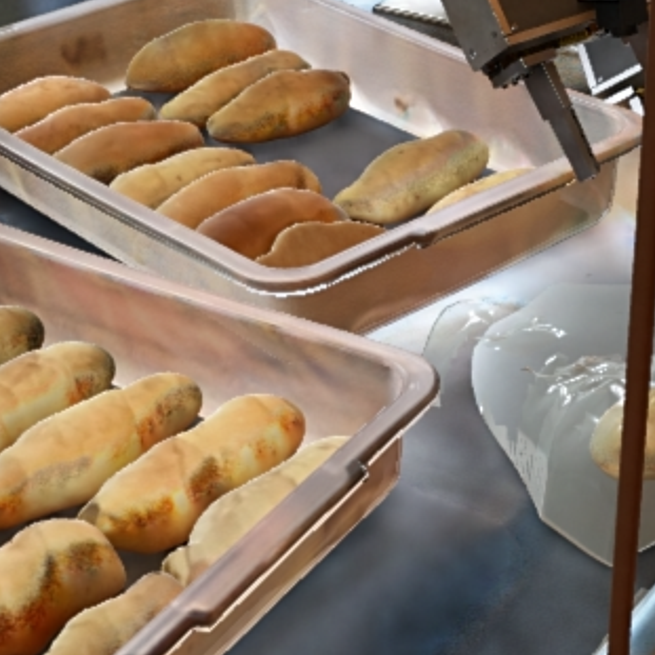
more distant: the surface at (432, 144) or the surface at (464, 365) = the surface at (432, 144)
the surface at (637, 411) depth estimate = 13.7 inches
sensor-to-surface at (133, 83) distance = 55.2 inches
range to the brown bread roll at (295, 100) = 52.0 inches
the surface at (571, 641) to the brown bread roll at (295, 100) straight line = 24.6 inches
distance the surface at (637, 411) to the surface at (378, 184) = 33.5 inches
